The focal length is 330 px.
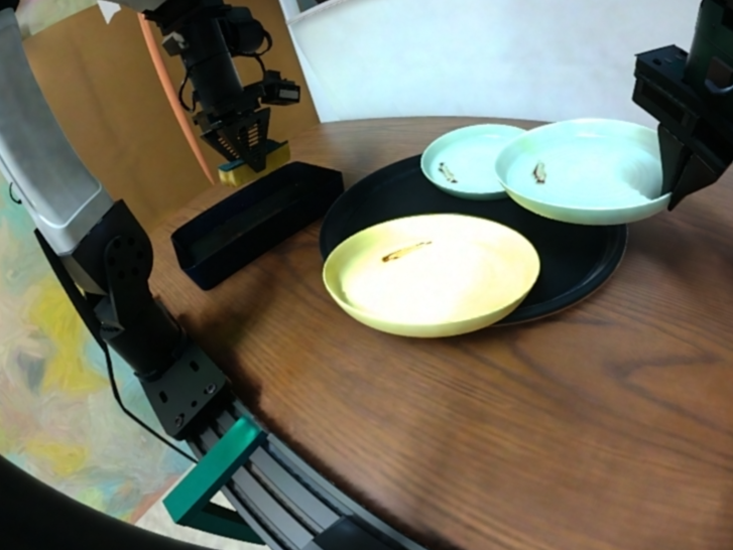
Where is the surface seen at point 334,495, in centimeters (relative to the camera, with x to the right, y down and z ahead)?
(-1.9, 13.1, 16.2)

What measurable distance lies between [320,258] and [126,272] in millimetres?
223

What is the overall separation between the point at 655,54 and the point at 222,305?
18.07 inches

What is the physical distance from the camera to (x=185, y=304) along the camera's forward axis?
1.269 feet

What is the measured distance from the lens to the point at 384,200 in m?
0.445

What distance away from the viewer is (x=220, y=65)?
287mm

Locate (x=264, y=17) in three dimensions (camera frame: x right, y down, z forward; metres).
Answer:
(-0.303, -0.768, 0.722)

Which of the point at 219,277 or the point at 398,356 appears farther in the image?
the point at 219,277

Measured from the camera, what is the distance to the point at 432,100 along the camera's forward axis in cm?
72.4

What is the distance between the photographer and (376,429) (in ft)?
0.681

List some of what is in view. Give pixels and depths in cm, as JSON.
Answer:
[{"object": "yellow dirty plate", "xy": [464, 258], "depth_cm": 29.8}, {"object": "black rectangular tray", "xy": [281, 215], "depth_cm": 41.2}]

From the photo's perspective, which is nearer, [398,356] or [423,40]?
[398,356]

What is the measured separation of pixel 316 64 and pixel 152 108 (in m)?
0.506

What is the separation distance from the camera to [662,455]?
0.123 m

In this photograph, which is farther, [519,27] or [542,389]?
[519,27]

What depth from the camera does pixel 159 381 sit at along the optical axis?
238 millimetres

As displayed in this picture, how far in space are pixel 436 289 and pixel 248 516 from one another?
0.720 feet

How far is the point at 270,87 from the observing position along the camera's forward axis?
35.0cm
